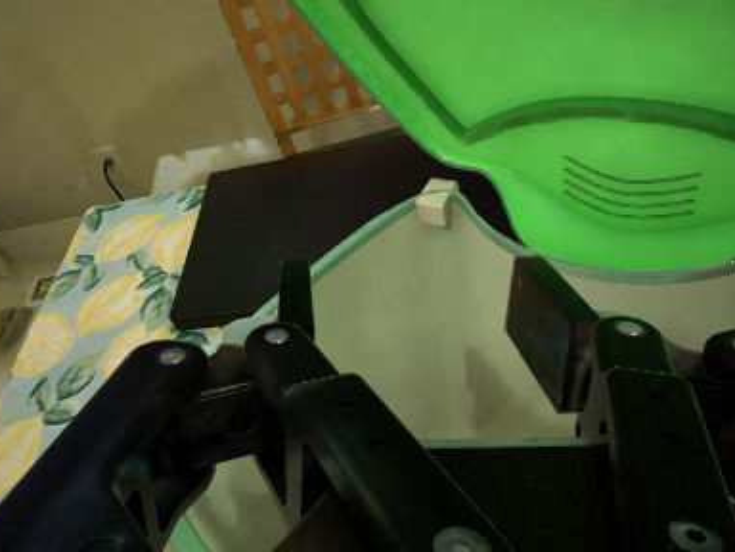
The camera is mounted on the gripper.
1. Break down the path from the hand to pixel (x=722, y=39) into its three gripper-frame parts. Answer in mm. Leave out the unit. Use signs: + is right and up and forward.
112, 55, 69
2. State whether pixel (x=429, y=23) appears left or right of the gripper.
right
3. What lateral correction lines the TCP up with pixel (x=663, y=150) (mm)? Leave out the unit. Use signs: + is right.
108
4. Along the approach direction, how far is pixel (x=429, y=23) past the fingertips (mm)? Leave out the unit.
128
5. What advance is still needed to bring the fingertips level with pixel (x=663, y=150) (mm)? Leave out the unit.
81
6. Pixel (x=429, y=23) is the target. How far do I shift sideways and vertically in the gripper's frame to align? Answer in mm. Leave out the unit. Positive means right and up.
28, 57
